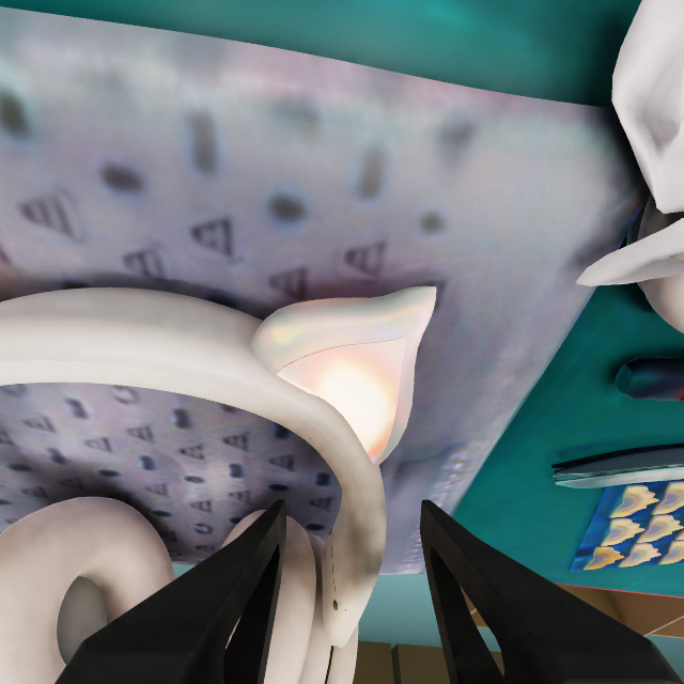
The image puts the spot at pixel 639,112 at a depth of 8.2 cm.
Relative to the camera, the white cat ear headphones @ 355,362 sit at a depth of 9.4 cm.
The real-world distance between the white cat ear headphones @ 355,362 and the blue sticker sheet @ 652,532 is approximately 24.8 cm.
